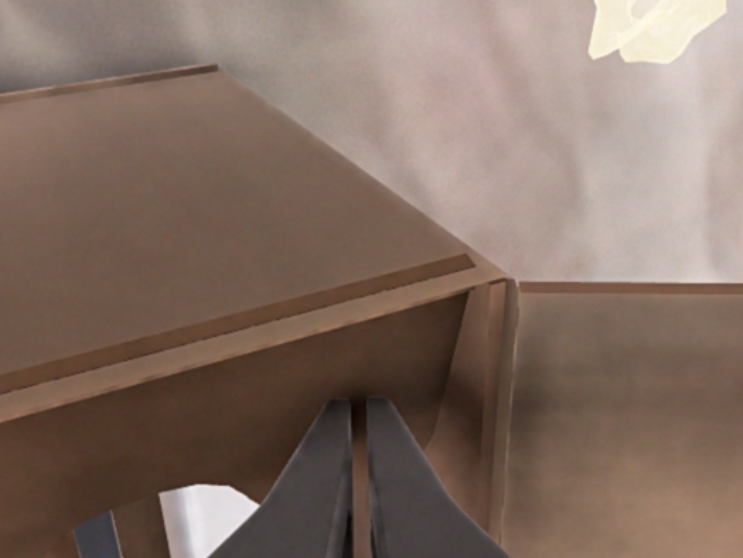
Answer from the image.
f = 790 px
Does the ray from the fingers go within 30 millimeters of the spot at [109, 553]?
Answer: no
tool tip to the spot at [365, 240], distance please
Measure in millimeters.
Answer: 28 millimeters, roughly.
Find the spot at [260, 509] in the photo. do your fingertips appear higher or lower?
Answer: The fingertips are higher in the photo.
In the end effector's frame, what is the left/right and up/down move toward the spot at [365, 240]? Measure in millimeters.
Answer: Go 1 millimeter to the right and 26 millimeters up.
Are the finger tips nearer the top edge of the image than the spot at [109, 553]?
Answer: Yes.
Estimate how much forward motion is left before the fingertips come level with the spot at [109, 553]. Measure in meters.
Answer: Approx. 0.022 meters.
